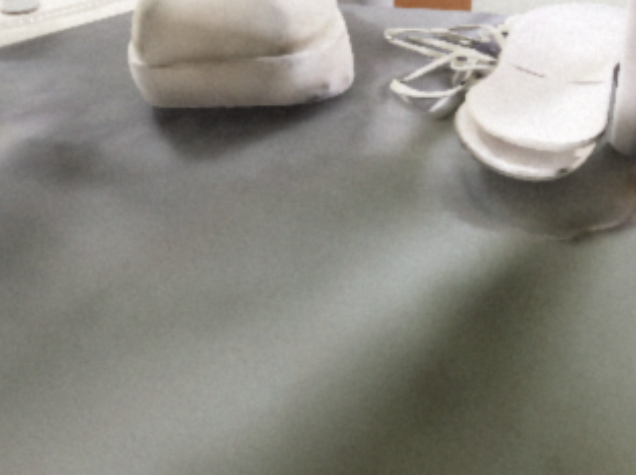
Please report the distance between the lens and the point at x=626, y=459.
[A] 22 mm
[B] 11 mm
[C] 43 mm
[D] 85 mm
[D] 85 mm
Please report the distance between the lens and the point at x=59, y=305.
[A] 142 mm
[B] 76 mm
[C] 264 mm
[A] 142 mm
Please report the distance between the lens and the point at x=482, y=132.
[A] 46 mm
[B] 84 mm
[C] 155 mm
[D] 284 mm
[C] 155 mm
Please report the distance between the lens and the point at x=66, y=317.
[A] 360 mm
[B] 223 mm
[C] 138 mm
[C] 138 mm
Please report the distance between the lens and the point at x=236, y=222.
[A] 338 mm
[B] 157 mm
[B] 157 mm
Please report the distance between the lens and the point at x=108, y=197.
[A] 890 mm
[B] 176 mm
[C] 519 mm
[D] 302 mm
[B] 176 mm
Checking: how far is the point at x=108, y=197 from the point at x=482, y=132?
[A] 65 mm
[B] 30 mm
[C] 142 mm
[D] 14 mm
[C] 142 mm
